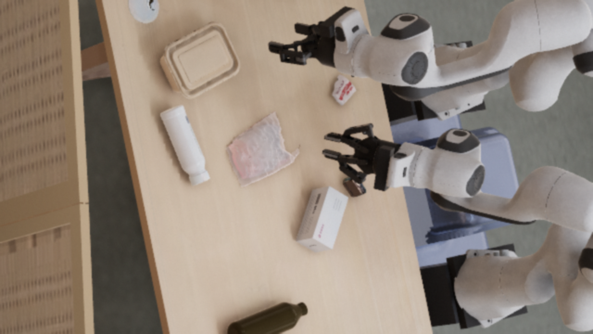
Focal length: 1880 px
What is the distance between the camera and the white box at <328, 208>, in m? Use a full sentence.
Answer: Measured from the camera, the white box at <328, 208> is 4.16 metres away.
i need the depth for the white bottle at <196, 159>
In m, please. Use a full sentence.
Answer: Relative to the camera, the white bottle at <196, 159> sits at a depth of 3.98 metres.
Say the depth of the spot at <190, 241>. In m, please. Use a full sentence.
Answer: Seen from the camera, the spot at <190, 241> lies at a depth of 4.00 metres.
